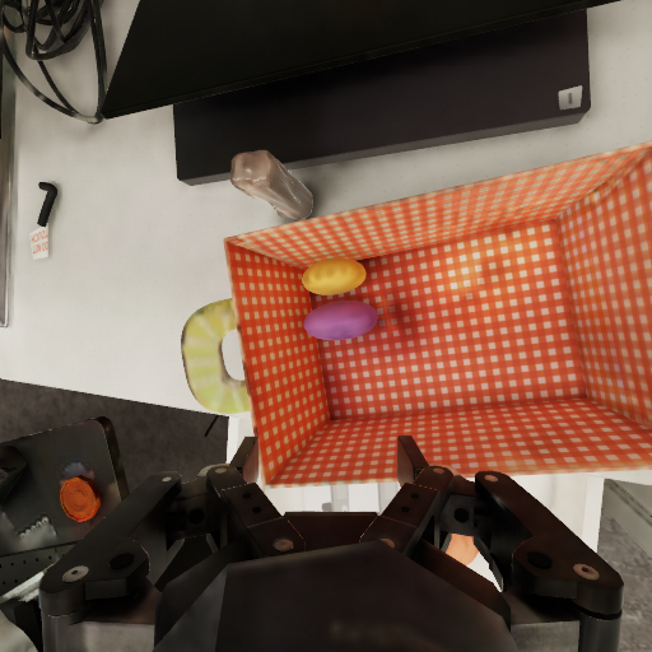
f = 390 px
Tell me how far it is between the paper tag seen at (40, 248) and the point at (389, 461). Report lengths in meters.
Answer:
0.451 metres
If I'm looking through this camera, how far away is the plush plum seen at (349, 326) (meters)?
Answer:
0.302 metres
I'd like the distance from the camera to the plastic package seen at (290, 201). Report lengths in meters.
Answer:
0.308 metres
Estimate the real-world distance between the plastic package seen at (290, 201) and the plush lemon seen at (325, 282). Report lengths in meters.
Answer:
0.070 metres
